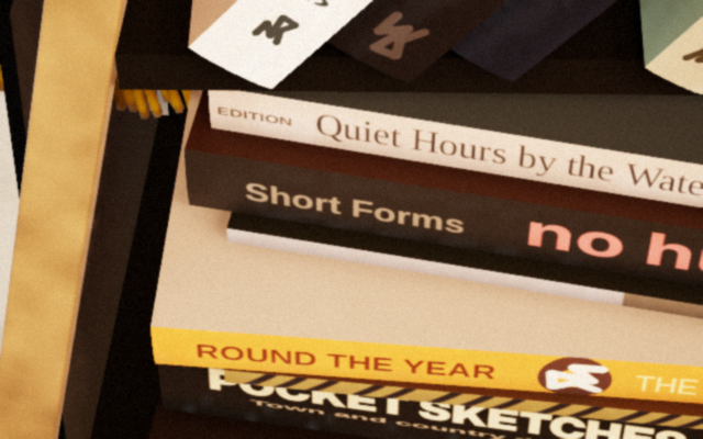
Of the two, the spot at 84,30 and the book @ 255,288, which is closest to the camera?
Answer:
the spot at 84,30
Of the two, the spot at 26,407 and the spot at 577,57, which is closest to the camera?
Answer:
the spot at 577,57
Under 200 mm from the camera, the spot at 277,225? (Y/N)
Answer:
N
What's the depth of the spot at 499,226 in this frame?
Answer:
about 561 mm
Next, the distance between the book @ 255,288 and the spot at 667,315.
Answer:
about 107 mm
